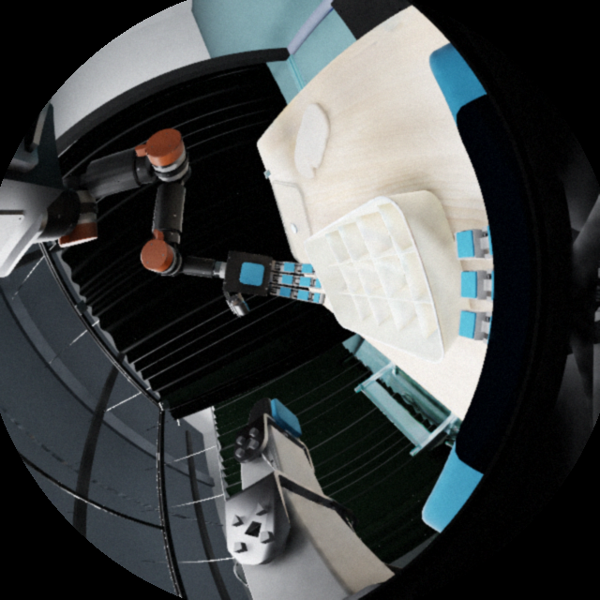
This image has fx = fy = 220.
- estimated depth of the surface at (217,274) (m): 0.52
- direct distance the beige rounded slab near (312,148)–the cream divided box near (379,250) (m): 0.23
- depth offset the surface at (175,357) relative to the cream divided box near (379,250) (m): 1.35
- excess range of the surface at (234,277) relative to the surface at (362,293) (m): 0.14
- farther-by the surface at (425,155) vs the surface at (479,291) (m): 0.04
